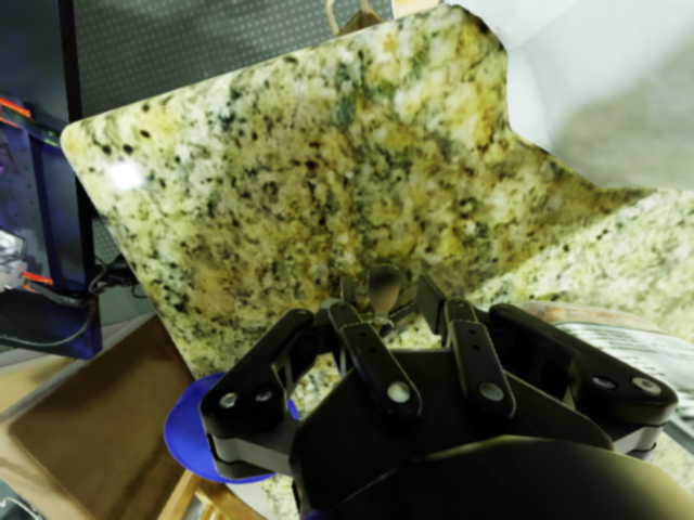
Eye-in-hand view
(1) What's the 3D distance pixel (137, 105) to pixel (267, 160)? No need to be exact. Spell it out.
Solution: Nine centimetres
(2) closer to camera: pixel (596, 24) or pixel (273, 285)?
Solution: Pixel (596, 24)
(3) Pixel (267, 160) is how far from the camera? No need to be exact. Spell it out.
Solution: Seventeen centimetres
(4) Estimate how far from the lens pixel (428, 154) is. No need to be exact. Spell it out.
Solution: Seventeen centimetres
(5) What's the z-distance of pixel (137, 105) from the camera? No need to be exact. Spell it out.
Solution: Sixteen centimetres
